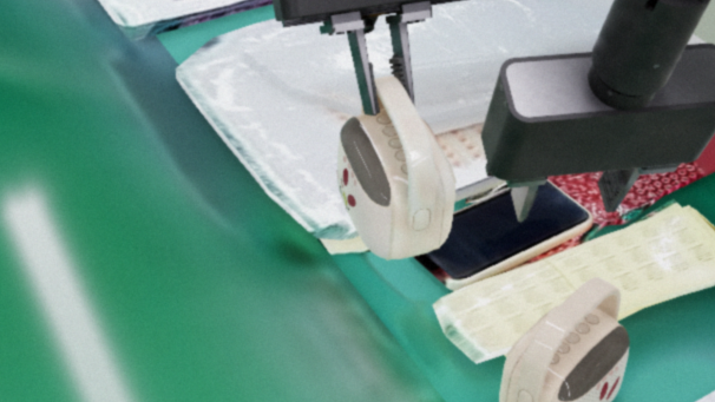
Of point (313, 185) and point (261, 5), the lower depth value goes to point (313, 185).
In this image, the depth of point (172, 17) is roughly 1.50 metres.
Of the two, point (699, 267) and point (673, 14), the farther is point (699, 267).
The estimated depth of point (342, 242) from the camera is 1.27 metres.
